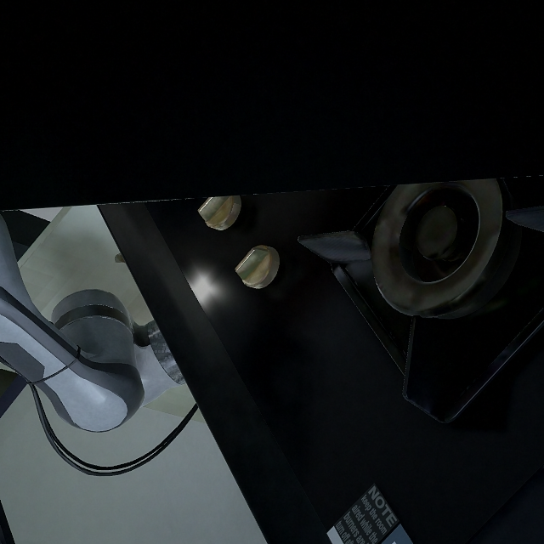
1. Need the farther of the burner grate at (422, 379) and the knob at (263, 257) from the camera.
The knob
2. the depth at the point at (287, 9)? No need to be exact.
Around 46 centimeters
3. Let me know the depth of the point at (112, 265). No need to be exact.
Around 163 centimeters
4. What's the depth of the point at (516, 471) in this frame? No need to be exact.
Around 91 centimeters
5. Checking: how far is the point at (248, 198) from my camera right now? No need to be exact.
Around 121 centimeters
6. Find the depth of the point at (277, 433). No need to be exact.
Around 109 centimeters
